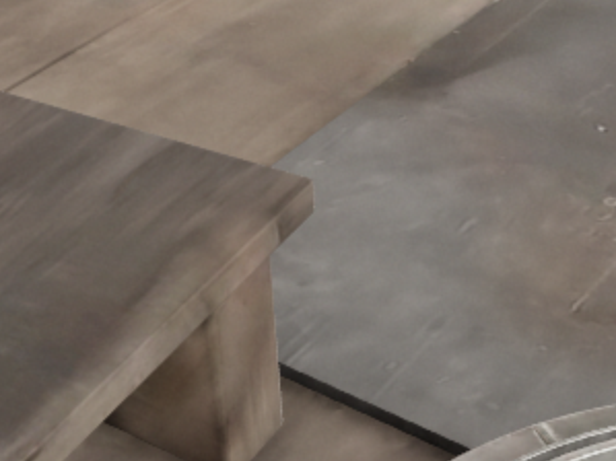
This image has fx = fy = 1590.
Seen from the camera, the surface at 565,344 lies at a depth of 57 centimeters.
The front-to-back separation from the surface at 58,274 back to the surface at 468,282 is 12 centimeters.
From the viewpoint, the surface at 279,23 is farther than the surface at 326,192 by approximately 14 centimeters.
